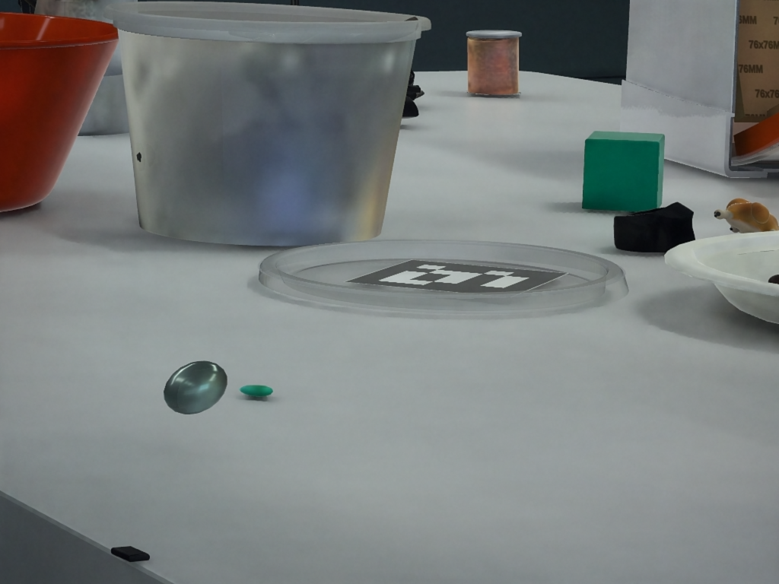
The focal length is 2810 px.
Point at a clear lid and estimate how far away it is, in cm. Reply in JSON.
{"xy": [413, 269], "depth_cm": 91.5}
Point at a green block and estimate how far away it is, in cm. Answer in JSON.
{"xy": [608, 186], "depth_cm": 109.2}
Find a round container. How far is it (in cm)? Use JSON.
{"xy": [244, 109], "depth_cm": 94.6}
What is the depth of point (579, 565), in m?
0.554
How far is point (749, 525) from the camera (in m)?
0.591
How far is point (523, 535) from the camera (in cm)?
57.7
